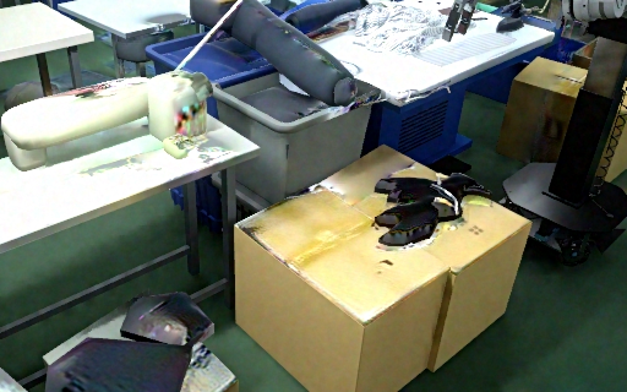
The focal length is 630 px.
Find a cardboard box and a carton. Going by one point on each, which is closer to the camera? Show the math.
Cardboard box: at (489, 234), depth ≈ 227.3 cm
Carton: at (380, 305), depth ≈ 191.8 cm
Comparison: 191.8 < 227.3
Closer to the camera: carton
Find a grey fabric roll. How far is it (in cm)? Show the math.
Location: (293, 64)
Edges: (280, 72), (306, 36)
Span in the image = sqrt((306 - 280)^2 + (72 - 36)^2) = 44 px
True span ≈ 16.9 cm
Distance = focal length * true span / span in the image = 630 * 16.9 / 44 = 242.0 cm
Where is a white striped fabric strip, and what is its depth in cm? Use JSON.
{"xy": [442, 58], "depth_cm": 281.8}
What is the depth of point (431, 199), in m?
2.338
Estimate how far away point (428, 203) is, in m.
2.320
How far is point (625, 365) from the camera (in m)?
2.411
